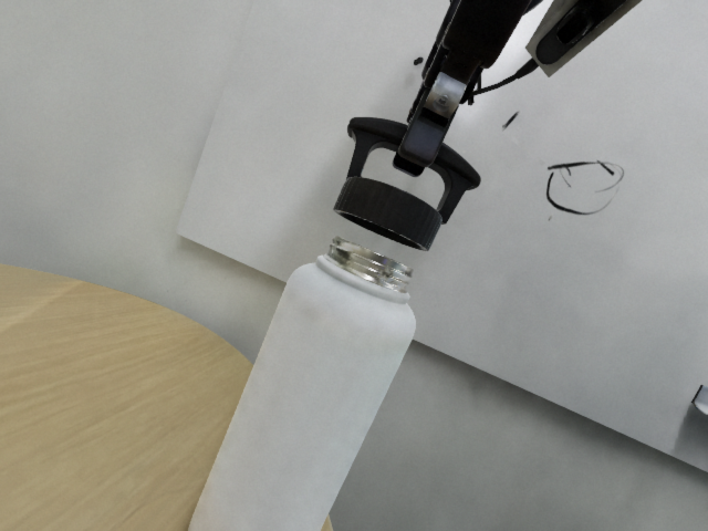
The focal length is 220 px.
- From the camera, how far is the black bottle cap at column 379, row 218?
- Roughly 0.112 m.
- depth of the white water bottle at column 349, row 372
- Roughly 0.108 m.
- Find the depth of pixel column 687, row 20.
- Roughly 0.281 m.
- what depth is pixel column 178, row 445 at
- Roughly 0.196 m.
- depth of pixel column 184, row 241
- Roughly 0.389 m.
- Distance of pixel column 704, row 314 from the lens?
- Roughly 0.303 m.
